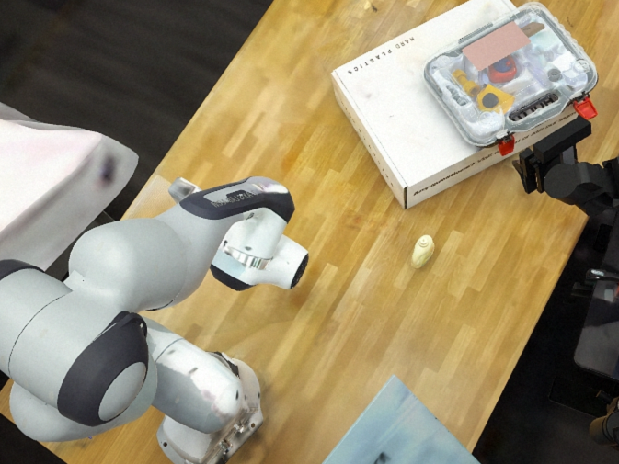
> Check: the pale yellow bottle @ (418, 256) nearer than 3 metres to camera? (Y/N)
Y.
> depth of the clear tool case @ (504, 56)
Use a full sentence.
The clear tool case @ (504, 56) is at a depth of 1.2 metres.
> Along the viewing direction, how far away is point (390, 208)? Use a full sentence.
In this image, the depth of point (390, 208) is roughly 1.4 metres.
> Tell me the distance between the clear tool case @ (504, 56) and the pale yellow bottle @ (418, 256). Use a full sentence.
The estimated distance from the pale yellow bottle @ (418, 256) to the clear tool case @ (504, 56) is 0.4 metres.
